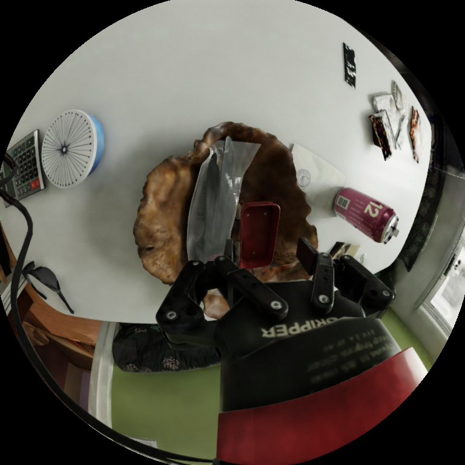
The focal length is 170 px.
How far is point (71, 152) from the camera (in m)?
0.114
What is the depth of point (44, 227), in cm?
16.2
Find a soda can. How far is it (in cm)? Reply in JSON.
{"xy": [369, 221], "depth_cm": 19.9}
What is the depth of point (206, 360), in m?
0.592
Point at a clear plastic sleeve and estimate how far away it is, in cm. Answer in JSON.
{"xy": [226, 172], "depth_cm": 17.3}
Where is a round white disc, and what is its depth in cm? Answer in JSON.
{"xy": [63, 157], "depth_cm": 11.2}
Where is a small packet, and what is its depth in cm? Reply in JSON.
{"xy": [380, 132], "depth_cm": 19.5}
